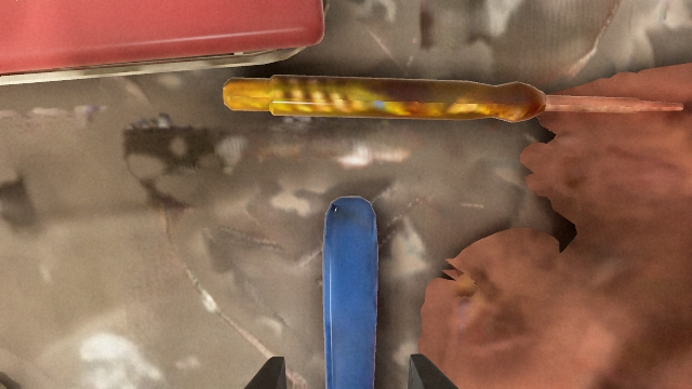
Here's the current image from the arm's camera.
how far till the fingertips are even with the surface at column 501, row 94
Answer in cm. 5.2 cm.
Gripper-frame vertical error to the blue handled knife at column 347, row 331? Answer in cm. Go 1.5 cm down.
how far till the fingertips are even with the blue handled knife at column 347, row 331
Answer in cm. 3.6 cm.
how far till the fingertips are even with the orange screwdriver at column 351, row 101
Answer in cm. 4.8 cm.
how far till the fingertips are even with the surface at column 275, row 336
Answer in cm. 4.3 cm.
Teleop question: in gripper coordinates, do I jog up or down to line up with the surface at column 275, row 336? Shift down.
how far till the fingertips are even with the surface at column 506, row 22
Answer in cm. 6.5 cm.
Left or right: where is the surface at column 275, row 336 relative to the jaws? Left for the surface at column 275, row 336.
